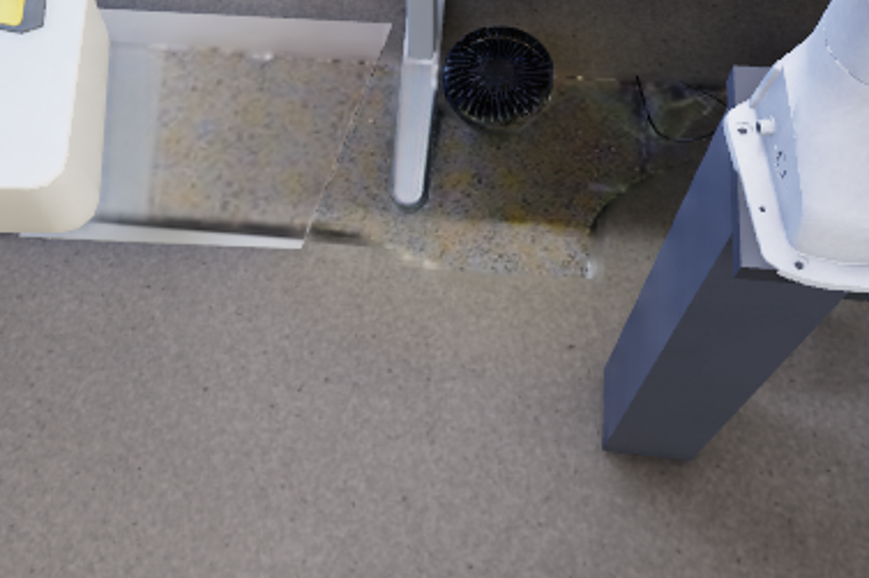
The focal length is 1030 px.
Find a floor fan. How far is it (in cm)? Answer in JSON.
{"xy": [492, 102], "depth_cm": 190.5}
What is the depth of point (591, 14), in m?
2.06
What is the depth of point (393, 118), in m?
2.00
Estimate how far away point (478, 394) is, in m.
1.75
